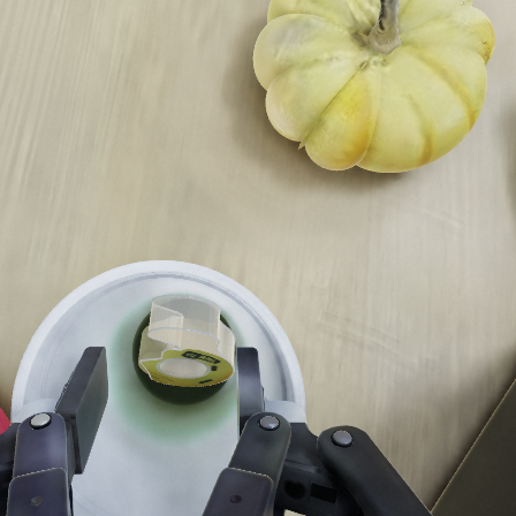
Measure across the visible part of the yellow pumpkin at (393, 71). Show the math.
Physical span ≈ 13.4 cm
Edges: (269, 3), (478, 117)
Span in the image = √((478 − 269)² + (117 − 3)²) = 238 px
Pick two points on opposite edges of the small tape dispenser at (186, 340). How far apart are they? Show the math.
Physical span ≈ 4.9 cm
Edges: (141, 335), (233, 347)
Span in the image = √((233 − 141)² + (347 − 335)²) = 93 px
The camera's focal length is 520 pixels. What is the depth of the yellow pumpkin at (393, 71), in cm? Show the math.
Depth = focal length × physical span ÷ span in the image = 520 × 13.4 ÷ 238 = 29.3 cm
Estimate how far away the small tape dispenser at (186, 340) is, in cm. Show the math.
Depth = focal length × physical span ÷ span in the image = 520 × 4.9 ÷ 93 = 27.4 cm
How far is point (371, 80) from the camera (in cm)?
28.0
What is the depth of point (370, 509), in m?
0.111
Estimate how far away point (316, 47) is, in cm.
28.1
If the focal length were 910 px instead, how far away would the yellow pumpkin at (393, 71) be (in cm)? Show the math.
Depth = focal length × physical span ÷ span in the image = 910 × 13.4 ÷ 238 = 51.2 cm
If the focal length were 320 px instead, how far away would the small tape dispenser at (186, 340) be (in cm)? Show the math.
Depth = focal length × physical span ÷ span in the image = 320 × 4.9 ÷ 93 = 16.9 cm
